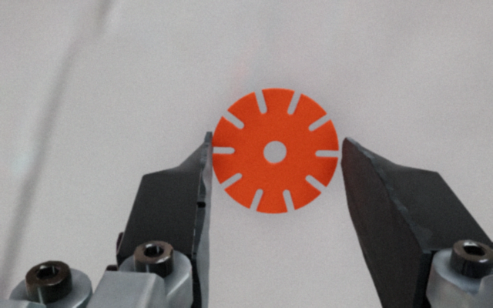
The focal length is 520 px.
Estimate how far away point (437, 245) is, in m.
0.076
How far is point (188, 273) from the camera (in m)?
0.069
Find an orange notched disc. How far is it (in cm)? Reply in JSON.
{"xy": [250, 152], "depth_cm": 13.3}
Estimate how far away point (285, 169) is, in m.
0.134
